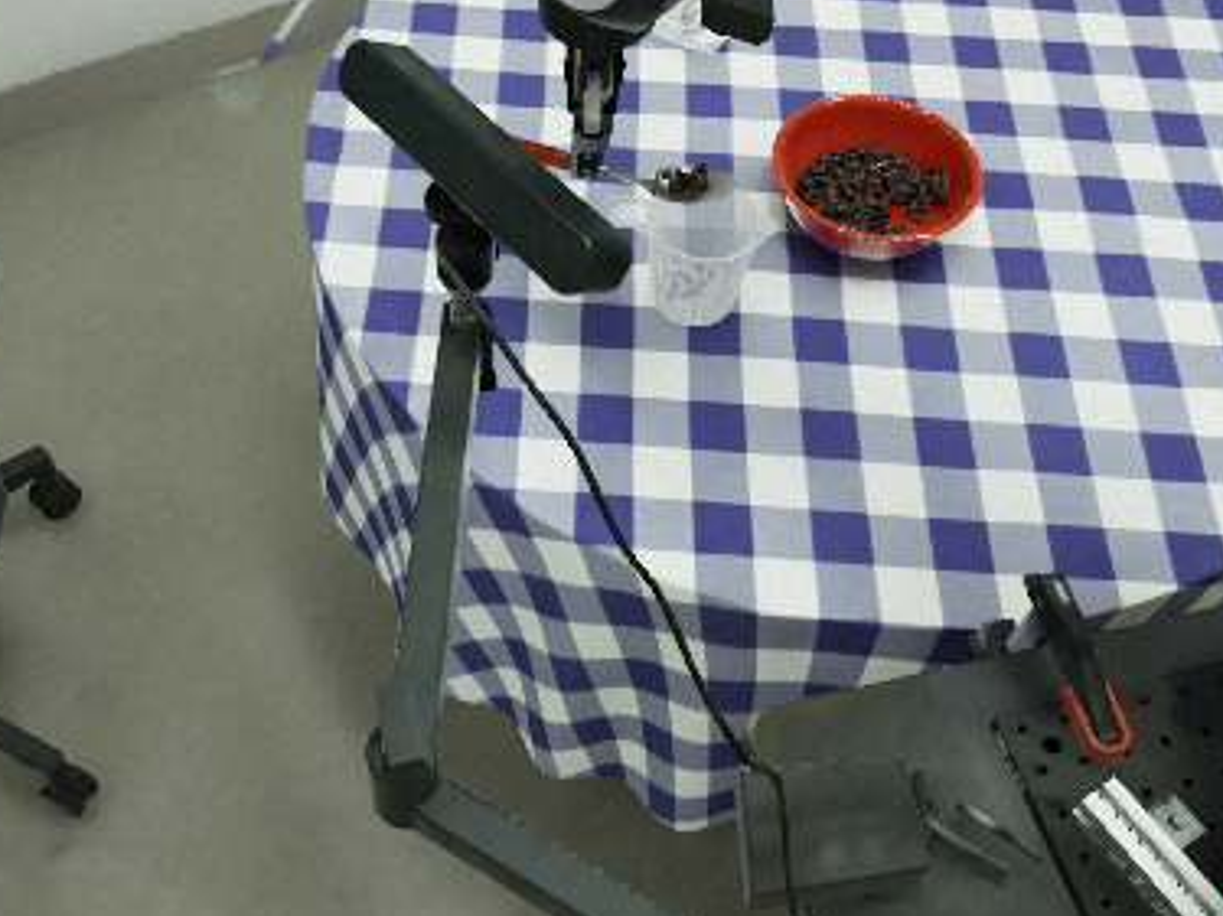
Width-wise, the red bowl comes in at 0.163m.
